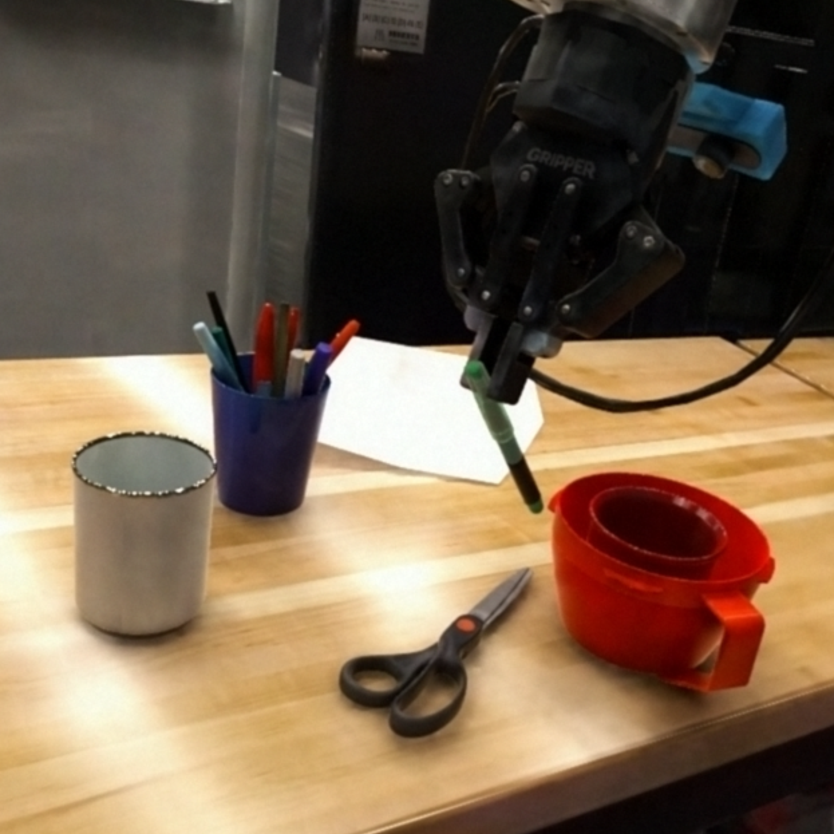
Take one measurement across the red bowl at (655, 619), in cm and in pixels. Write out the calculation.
Real span ≈ 12.3 cm
Edge pixels: (551, 553), (752, 600)
Span in pixels = √((752 - 551)² + (600 - 553)²) = 206 px
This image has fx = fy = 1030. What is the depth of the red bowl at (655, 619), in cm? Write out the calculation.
Depth = focal length · real span / span in pixels = 1030 · 12.3 / 206 = 61.5 cm
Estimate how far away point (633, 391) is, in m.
1.090
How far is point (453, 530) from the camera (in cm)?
75.0
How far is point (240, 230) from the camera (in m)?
1.704
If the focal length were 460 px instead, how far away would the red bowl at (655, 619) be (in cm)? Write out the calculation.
Depth = focal length · real span / span in pixels = 460 · 12.3 / 206 = 27.5 cm
